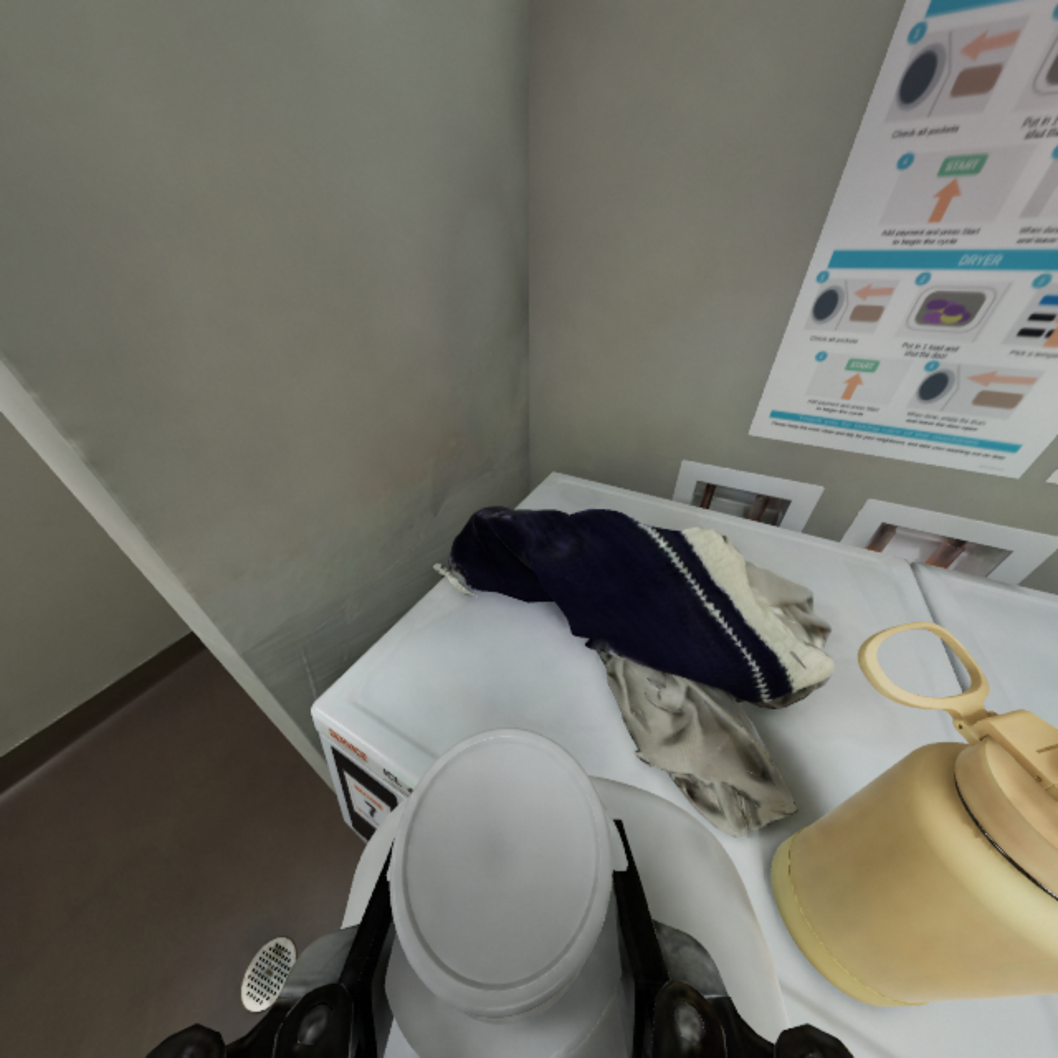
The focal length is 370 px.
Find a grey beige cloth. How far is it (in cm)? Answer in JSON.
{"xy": [698, 724], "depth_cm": 37.3}
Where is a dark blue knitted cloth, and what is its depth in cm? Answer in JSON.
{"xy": [637, 612], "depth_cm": 42.3}
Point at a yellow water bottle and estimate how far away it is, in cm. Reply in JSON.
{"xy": [906, 890], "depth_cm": 19.3}
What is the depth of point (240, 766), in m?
1.403
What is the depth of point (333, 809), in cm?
129.3
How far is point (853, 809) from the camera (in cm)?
23.5
